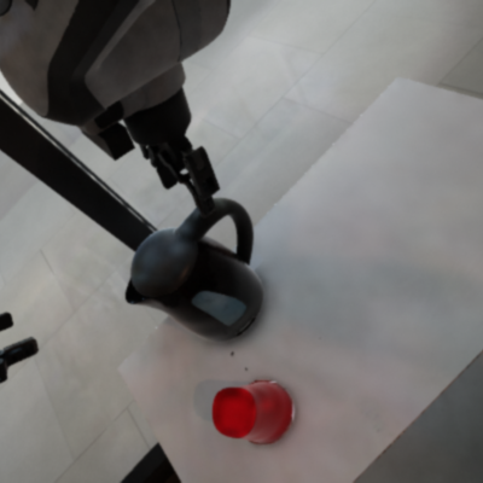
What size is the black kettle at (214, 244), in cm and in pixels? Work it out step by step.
Physical size ≈ 20.7 cm
Opposite edges: (177, 322), (236, 201)
Apparent size = √((236 - 177)² + (322 - 201)²) = 135 px
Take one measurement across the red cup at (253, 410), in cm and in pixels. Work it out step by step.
Physical size ≈ 9.4 cm
Opposite edges: (253, 381), (253, 444)
Apparent size = 444 - 381 = 63 px
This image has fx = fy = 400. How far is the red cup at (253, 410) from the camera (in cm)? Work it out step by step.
Depth = focal length × physical size / apparent size = 400 × 9.4 / 63 = 59.7 cm
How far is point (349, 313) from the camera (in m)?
0.616
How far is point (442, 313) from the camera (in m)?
0.555
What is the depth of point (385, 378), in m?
0.552
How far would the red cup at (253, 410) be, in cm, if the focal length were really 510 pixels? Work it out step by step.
Depth = focal length × physical size / apparent size = 510 × 9.4 / 63 = 76.1 cm
